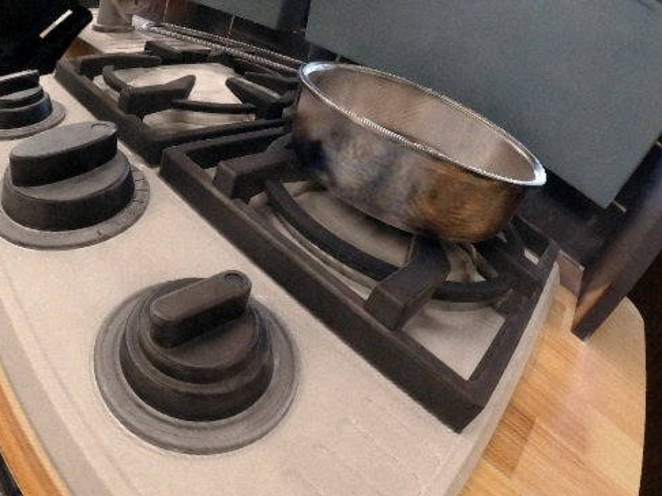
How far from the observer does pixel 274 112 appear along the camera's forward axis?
0.623ft

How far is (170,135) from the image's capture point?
0.492ft

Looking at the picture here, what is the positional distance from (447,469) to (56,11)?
1.332 feet

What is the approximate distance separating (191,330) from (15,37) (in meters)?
0.350

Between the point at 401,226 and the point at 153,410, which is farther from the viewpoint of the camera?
the point at 401,226

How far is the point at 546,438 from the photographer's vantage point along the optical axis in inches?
4.54

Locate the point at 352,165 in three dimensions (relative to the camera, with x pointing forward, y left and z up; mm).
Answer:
(115, -6, 24)

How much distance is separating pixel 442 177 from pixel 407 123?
90 millimetres

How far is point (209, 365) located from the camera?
7.3 cm

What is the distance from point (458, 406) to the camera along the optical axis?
9.3 centimetres

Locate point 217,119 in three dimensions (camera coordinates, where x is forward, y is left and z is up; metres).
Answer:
(0.196, 0.057, 0.066)

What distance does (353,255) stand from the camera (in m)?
0.116

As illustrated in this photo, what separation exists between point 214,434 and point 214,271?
0.051 metres

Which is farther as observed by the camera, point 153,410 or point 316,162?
point 316,162

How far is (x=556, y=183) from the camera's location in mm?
226

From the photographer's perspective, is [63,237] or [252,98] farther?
[252,98]

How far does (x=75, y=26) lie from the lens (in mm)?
280
